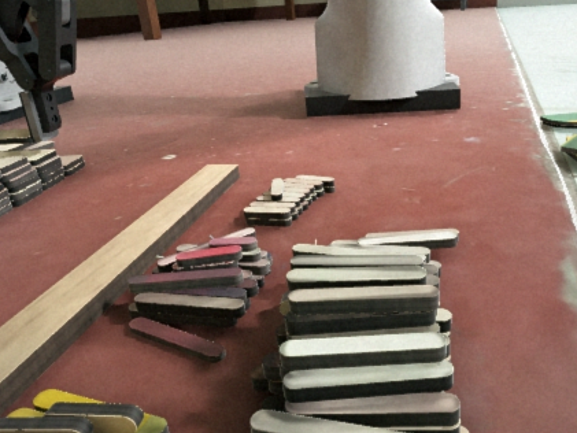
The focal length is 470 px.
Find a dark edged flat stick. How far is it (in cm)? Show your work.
Location: (344, 387)
Edges: (283, 387), (453, 375)
Span in pixels = sqrt((453 - 283)**2 + (387 - 375)**2) = 170 px
Actual span ~ 4.7 cm
Depth = focal length * actual span / span in pixels = 470 * 4.7 / 170 = 13.0 cm
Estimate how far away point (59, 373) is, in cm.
17.2
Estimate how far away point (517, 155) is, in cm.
36.7
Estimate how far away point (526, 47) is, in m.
1.133
